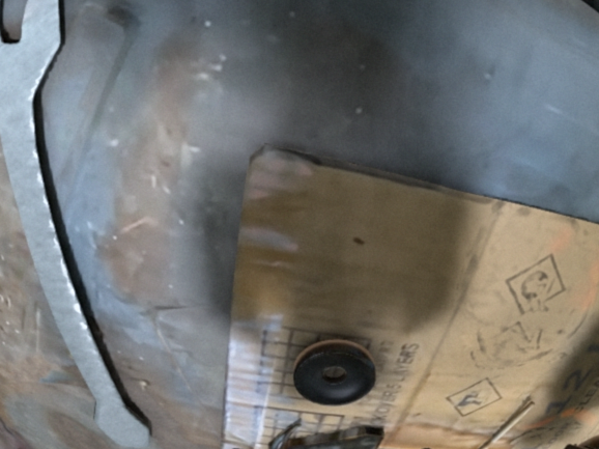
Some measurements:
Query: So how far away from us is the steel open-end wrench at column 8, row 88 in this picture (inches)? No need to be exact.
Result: About 5 inches
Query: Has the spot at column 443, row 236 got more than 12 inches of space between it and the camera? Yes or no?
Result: No
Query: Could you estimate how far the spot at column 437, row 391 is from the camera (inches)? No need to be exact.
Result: About 8 inches
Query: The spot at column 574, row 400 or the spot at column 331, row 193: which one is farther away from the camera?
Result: The spot at column 574, row 400
